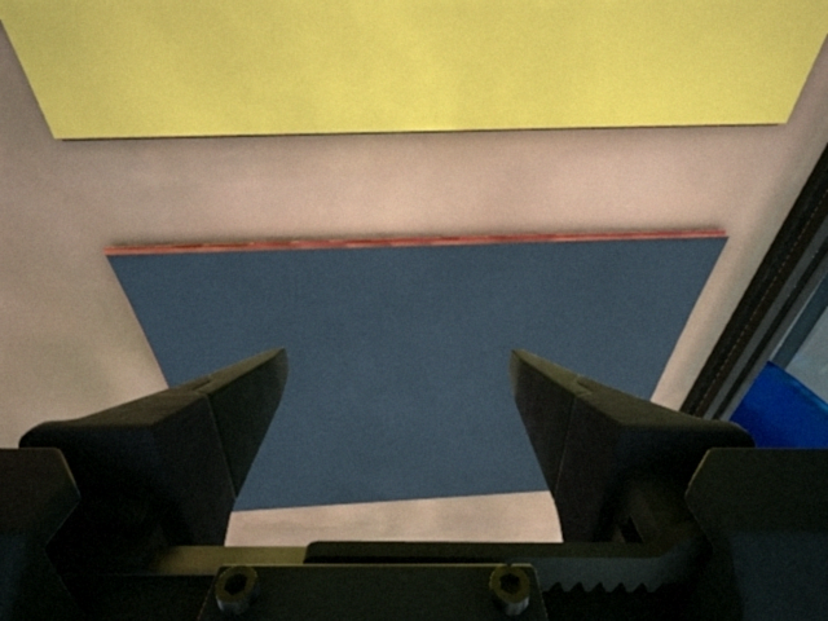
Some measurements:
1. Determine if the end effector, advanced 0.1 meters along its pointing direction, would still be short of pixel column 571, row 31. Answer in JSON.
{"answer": false}
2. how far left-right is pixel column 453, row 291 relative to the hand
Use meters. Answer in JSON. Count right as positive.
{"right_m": 0.027}
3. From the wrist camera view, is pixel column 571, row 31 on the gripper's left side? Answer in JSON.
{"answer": false}
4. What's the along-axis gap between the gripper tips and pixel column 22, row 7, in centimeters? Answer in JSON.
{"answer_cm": 4.6}
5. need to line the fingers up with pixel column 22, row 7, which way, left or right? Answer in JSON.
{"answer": "left"}
